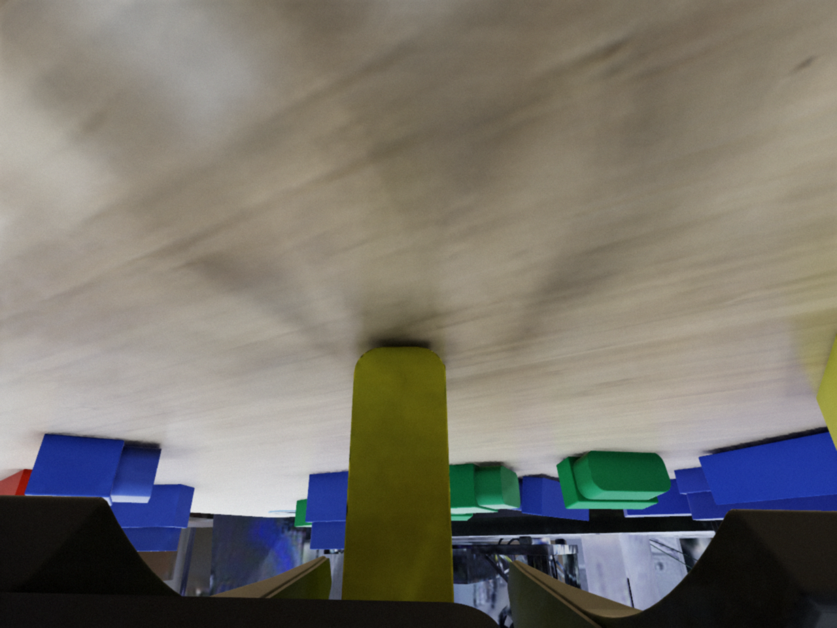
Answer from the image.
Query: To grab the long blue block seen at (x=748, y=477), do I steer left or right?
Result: Right.
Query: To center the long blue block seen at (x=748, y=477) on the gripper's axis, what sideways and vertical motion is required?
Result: Right by 8.1 inches, down by 3.1 inches.
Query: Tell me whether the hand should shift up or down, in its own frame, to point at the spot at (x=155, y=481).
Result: Down.
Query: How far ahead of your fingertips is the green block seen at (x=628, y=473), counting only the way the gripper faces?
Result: 5.9 inches.
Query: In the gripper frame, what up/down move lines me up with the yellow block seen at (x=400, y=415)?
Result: Up by 1.9 inches.
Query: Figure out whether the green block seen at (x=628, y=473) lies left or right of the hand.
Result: Right.
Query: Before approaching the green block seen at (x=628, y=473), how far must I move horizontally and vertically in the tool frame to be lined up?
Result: Right by 5.4 inches, down by 3.6 inches.
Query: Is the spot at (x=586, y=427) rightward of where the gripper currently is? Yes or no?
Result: Yes.
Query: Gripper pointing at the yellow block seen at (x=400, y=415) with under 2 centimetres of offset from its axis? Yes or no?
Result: No.
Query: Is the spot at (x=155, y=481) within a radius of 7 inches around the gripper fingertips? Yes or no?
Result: No.
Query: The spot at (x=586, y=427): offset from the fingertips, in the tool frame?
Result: Right by 3.5 inches, down by 1.1 inches, forward by 4.4 inches.
